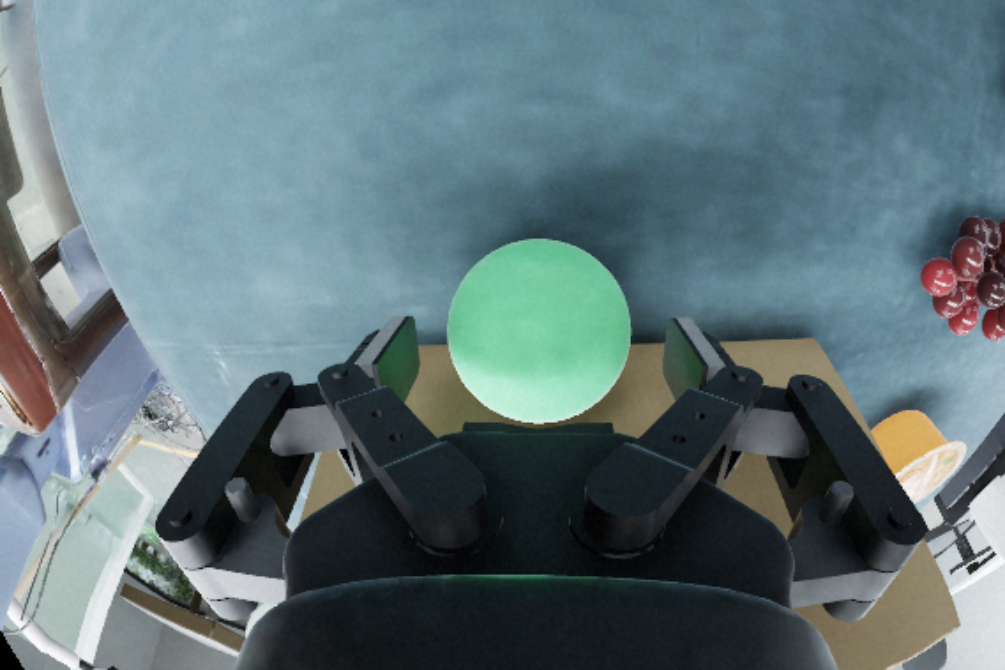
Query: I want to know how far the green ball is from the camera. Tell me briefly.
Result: I'd estimate 124mm.
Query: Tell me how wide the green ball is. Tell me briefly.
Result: My estimate is 58mm.
